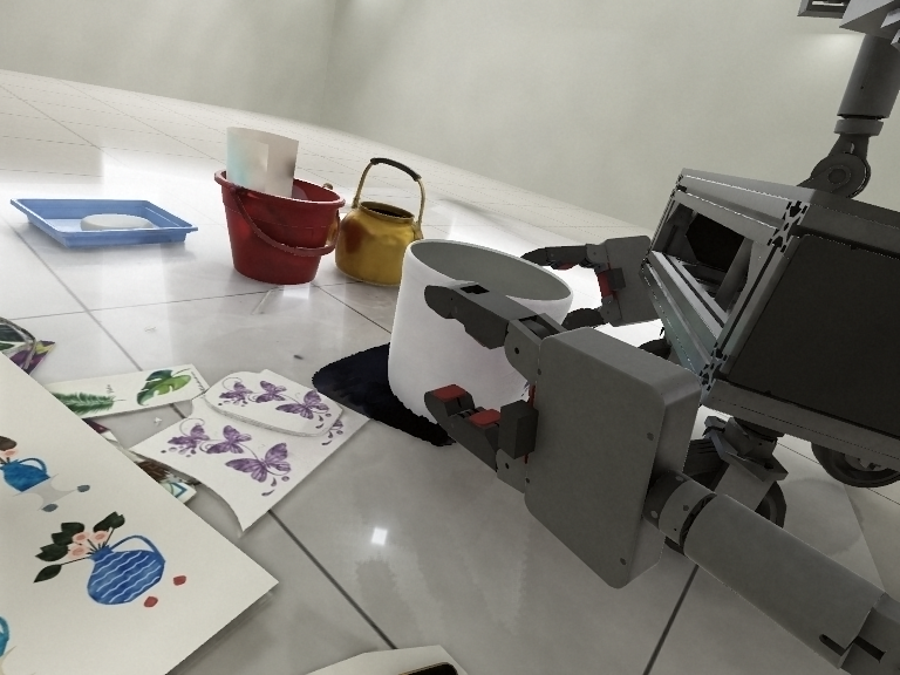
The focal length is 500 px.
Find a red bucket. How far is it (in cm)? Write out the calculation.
Pixel: (275, 250)
Edge pixels: (227, 223), (338, 238)
Apparent span = sqrt((338 - 227)^2 + (238 - 223)^2) = 112 px
Physical span ≈ 21.9 cm
Distance from the camera = focal length * physical span / apparent span = 500 * 21.9 / 112 = 97.8 cm
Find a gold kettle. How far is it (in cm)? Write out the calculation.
Pixel: (379, 239)
Edge pixels: (356, 278), (411, 168)
Apparent span = sqrt((411 - 356)^2 + (278 - 168)^2) = 123 px
Physical span ≈ 27.3 cm
Distance from the camera = focal length * physical span / apparent span = 500 * 27.3 / 123 = 111.0 cm
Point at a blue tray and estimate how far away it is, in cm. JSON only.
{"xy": [65, 229], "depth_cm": 98.5}
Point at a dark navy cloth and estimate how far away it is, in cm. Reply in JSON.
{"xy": [368, 376], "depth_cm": 76.5}
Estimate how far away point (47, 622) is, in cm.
35.2
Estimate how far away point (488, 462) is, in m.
0.502
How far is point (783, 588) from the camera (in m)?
0.270
